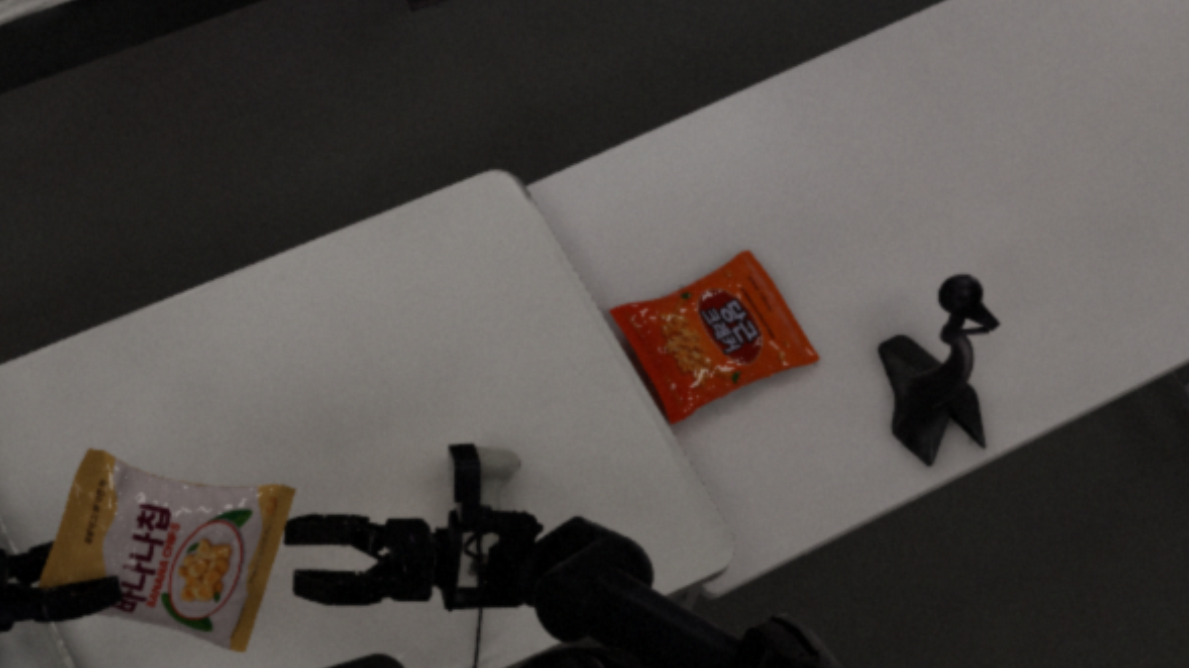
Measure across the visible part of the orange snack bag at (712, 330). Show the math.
Physical size ~ 14.7 cm
Opposite edges: (692, 282), (738, 388)
Size in the image = sqrt((738 - 692)**2 + (388 - 282)**2) = 116 px
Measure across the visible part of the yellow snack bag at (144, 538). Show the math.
Physical size ~ 22.7 cm
Opposite edges: (62, 517), (270, 570)
Size in the image = sqrt((270 - 62)**2 + (570 - 517)**2) = 215 px
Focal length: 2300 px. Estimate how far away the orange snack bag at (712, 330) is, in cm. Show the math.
Depth = focal length * physical size / size in the image = 2300 * 14.7 / 116 = 291.5 cm
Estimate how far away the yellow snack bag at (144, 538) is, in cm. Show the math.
Depth = focal length * physical size / size in the image = 2300 * 22.7 / 215 = 242.8 cm
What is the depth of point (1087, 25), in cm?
307.0
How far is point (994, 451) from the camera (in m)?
2.830
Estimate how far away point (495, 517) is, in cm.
238.6
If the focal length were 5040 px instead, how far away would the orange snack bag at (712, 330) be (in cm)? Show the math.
Depth = focal length * physical size / size in the image = 5040 * 14.7 / 116 = 638.7 cm
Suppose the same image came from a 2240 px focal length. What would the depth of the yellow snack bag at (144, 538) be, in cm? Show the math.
Depth = focal length * physical size / size in the image = 2240 * 22.7 / 215 = 236.5 cm
